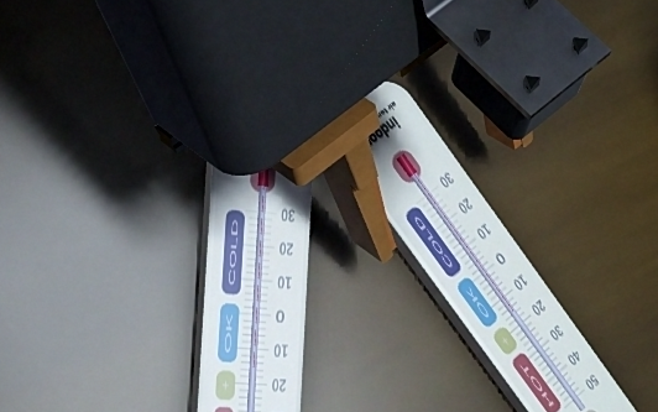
**Question:** Tell me how far it is between the white thermometer at (510, 340) and pixel (559, 392). I need it in mm. Tell me briefly.
**Answer:** ~23 mm

**Question:** Estimate, in the real 3D scene, the distance from pixel (4, 389) to pixel (502, 356). I need it in mm. Tell me briefly.
**Answer:** roughly 149 mm

**Question:** Find the distance between pixel (559, 392) and the camera. I need it in mm. Tell me briefly.
**Answer:** 380 mm from the camera.

**Question:** So how far away from us is the white thermometer at (510, 340) in this picture? I need it in mm. Tell me briefly.
**Answer:** The camera is 377 mm from the white thermometer at (510, 340).

**Question:** Find the distance between pixel (4, 389) and the camera. I need it in mm. Tell me briefly.
**Answer:** It's about 337 mm away.

